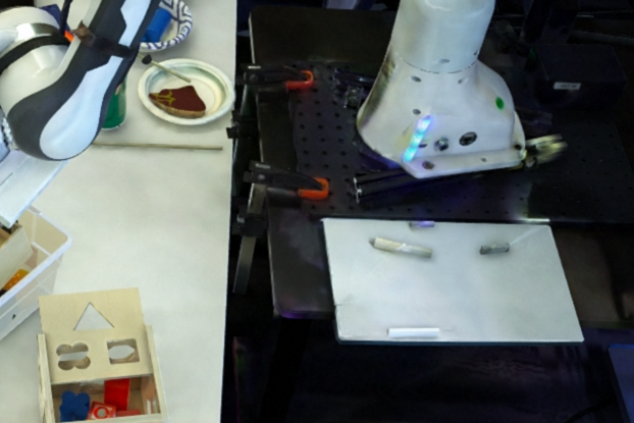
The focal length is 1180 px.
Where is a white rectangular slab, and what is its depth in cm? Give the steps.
Pixel: (493, 299)
Opposite edges: (330, 281), (567, 285)
Apparent size = sqrt((567 - 330)**2 + (285 - 281)**2) = 237 px
Physical size ~ 29.9 cm
Distance from the camera = focal length * physical size / apparent size = 1180 * 29.9 / 237 = 148.9 cm
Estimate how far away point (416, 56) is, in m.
1.445
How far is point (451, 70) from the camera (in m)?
1.450
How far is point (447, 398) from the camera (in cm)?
247.7
